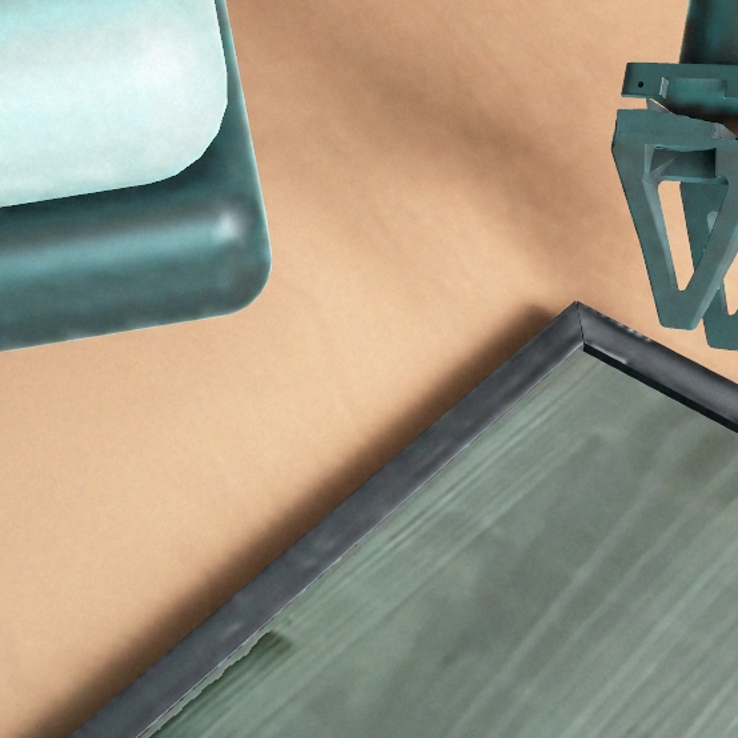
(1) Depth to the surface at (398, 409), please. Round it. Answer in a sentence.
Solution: Measured from the camera, the surface at (398, 409) is 80 cm away.
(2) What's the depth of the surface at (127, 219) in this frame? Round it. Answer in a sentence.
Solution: The camera is separated from the surface at (127, 219) by 75 cm.
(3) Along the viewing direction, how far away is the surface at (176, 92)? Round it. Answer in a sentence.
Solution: In this image, the depth of the surface at (176, 92) is roughly 71 cm.
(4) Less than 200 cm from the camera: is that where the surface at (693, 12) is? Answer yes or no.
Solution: yes
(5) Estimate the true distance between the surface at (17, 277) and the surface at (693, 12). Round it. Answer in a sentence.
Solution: The surface at (17, 277) and the surface at (693, 12) sit about 30 cm from each other.
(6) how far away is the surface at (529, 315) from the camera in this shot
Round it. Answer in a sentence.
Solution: The depth of the surface at (529, 315) is 84 cm.
